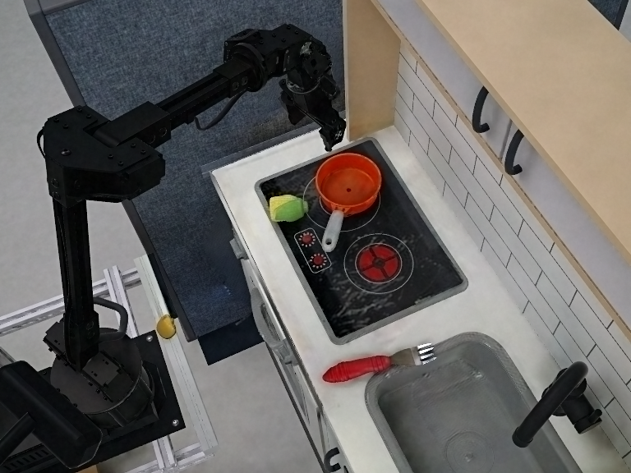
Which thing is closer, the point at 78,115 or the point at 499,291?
the point at 78,115

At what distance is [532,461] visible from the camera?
85.0cm

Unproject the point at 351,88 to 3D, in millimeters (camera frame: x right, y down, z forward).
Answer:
(48, -200, 953)

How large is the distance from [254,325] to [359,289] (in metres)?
0.769

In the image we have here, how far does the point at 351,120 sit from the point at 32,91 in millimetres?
1417

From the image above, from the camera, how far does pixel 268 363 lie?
1.593 metres

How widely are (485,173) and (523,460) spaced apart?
35.0cm

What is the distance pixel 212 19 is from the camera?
101.4 cm

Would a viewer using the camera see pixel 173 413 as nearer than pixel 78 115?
No

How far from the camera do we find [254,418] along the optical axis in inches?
60.14

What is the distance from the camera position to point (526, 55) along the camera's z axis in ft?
1.722

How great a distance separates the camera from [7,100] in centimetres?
206.8

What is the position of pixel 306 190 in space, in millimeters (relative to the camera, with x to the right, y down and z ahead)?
(-13, -65, 998)

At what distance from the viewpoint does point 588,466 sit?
78.5cm

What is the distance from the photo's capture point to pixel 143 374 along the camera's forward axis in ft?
2.679

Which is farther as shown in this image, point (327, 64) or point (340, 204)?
point (340, 204)

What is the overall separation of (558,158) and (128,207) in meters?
0.893
